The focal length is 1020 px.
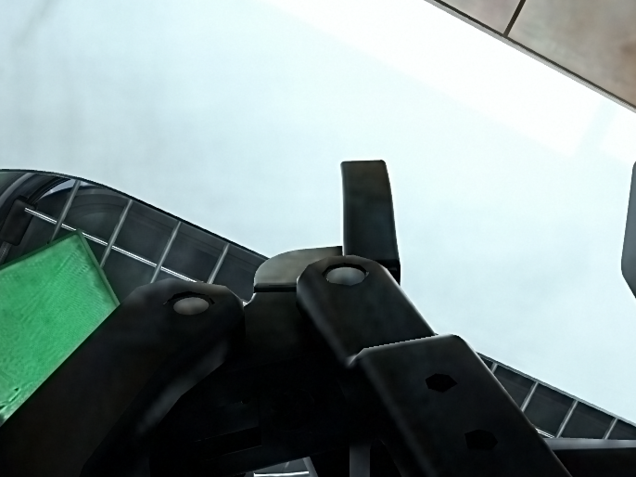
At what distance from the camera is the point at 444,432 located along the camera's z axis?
8.8 cm

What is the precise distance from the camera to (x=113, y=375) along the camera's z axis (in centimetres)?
10.5

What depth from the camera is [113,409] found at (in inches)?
3.91

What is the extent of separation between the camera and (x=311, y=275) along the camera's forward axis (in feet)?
0.401

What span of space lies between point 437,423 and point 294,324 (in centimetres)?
3.7

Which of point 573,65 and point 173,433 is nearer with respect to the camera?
point 173,433

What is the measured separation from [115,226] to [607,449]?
437 millimetres

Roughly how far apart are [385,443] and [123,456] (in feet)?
0.082

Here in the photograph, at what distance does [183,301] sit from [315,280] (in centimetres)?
1.6

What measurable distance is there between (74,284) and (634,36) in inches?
36.42

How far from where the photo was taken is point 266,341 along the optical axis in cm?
12.0

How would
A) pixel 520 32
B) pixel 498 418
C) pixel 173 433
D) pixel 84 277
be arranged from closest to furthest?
pixel 498 418 < pixel 173 433 < pixel 84 277 < pixel 520 32

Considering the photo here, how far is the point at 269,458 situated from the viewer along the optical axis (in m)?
0.123

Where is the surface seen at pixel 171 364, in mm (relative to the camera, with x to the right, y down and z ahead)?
(-15, 13, 107)

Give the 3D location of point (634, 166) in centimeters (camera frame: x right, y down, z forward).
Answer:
(5.1, -1.2, 16.3)

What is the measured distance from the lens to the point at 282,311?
0.414ft

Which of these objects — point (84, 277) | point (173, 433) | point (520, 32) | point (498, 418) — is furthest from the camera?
point (520, 32)

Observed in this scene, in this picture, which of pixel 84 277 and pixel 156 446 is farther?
pixel 84 277

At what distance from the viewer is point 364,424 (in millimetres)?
101

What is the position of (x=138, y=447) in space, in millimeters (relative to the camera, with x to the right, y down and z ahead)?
(-18, 20, 101)

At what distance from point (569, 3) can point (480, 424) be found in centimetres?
119.6

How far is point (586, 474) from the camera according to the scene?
0.307ft
